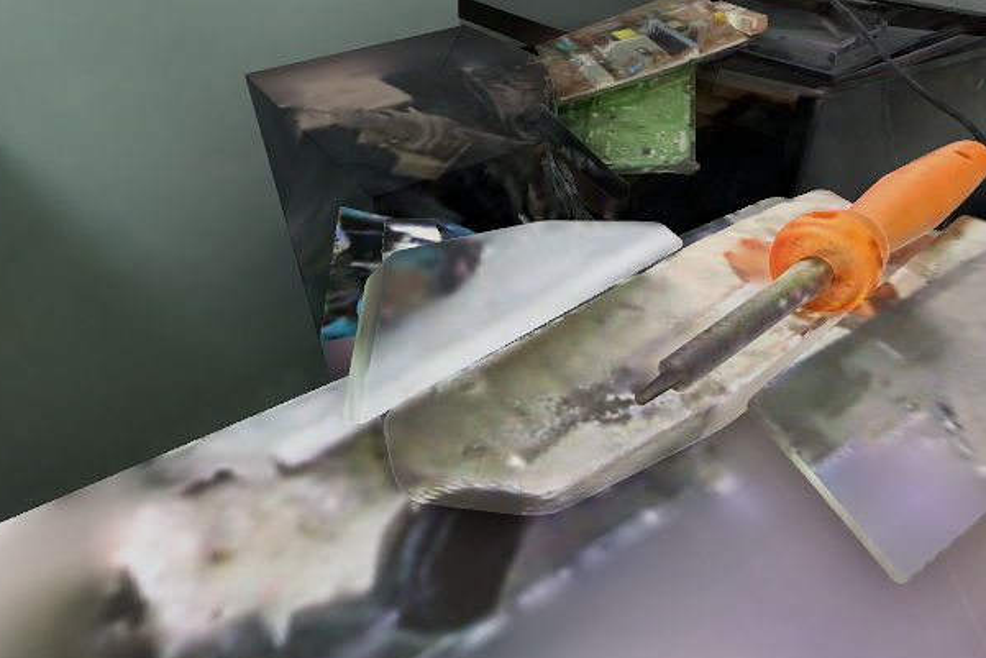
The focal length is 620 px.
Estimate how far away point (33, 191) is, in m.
0.75
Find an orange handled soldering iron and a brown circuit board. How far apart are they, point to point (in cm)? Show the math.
Orange handled soldering iron: pixel (857, 255), depth ≈ 15.5 cm
Brown circuit board: pixel (665, 28), depth ≈ 59.4 cm
Difference across the image ≈ 28.4 cm
Depth difference = 59.4 − 15.5 = 43.9 cm
Straight-line distance = √(difference across the image² + depth difference²) = √(28.4² + 43.9²) = 52.3 cm
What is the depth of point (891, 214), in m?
0.17
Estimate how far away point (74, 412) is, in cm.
93.8
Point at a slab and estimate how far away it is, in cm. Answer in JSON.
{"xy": [515, 283], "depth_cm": 15.4}
